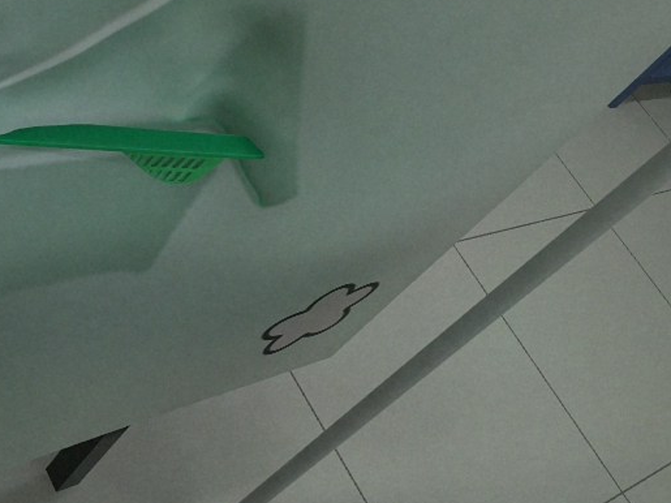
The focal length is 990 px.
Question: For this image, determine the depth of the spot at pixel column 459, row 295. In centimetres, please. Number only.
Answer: 208

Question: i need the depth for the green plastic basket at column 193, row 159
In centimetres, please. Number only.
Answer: 61

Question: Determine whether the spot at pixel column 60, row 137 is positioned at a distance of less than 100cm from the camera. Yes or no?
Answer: Yes.

